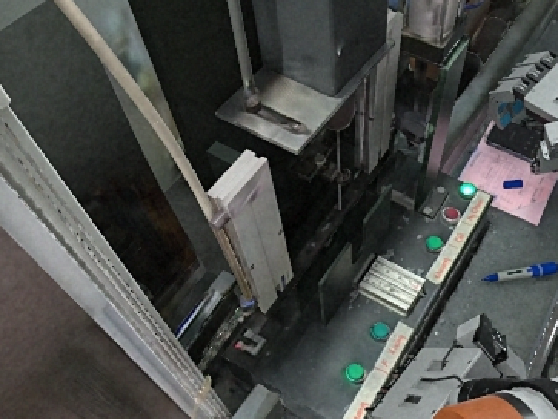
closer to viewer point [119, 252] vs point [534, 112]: point [119, 252]
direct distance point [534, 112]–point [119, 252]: 61.4 cm
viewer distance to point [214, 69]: 45.3 cm
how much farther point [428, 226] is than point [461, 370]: 33.8 cm
